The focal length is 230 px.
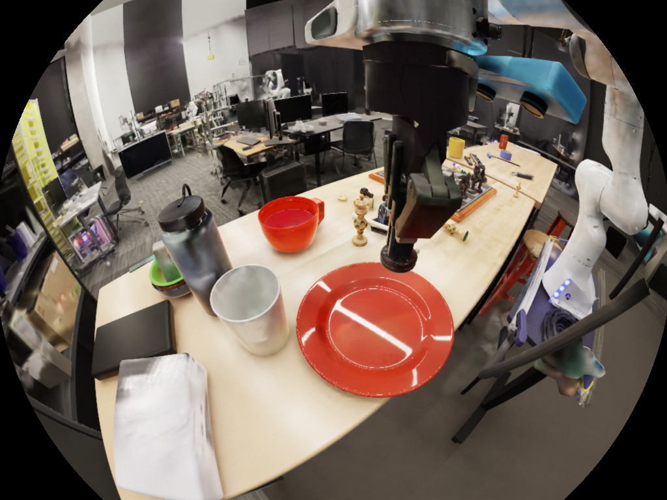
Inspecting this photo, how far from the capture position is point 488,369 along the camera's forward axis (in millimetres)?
313

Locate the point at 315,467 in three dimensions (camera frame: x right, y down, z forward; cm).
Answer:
(-8.8, 106.9, 80.0)

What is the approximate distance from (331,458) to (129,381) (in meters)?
1.087

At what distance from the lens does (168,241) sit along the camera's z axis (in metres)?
0.269

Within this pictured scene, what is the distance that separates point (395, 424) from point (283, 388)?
1.056 metres

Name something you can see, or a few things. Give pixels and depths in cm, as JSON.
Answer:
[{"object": "red cup", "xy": [279, 237], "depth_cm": 47.1}, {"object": "white cup", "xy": [240, 297], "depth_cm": 34.9}, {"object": "red plate", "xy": [359, 329], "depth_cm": 36.5}]

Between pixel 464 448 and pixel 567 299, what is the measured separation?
3.193 feet

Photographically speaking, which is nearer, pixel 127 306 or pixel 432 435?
pixel 127 306

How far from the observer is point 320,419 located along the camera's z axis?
25.9 cm

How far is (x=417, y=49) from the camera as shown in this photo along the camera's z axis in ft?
0.278

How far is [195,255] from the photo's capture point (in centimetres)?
29.3

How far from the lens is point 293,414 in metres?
0.265

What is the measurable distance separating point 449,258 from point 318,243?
12.20 inches

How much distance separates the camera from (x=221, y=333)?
363 millimetres

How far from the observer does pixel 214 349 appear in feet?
1.108

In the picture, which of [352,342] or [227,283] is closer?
[227,283]

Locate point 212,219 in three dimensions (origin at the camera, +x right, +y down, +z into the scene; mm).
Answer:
(-178, -44, 310)

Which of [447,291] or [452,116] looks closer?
[452,116]
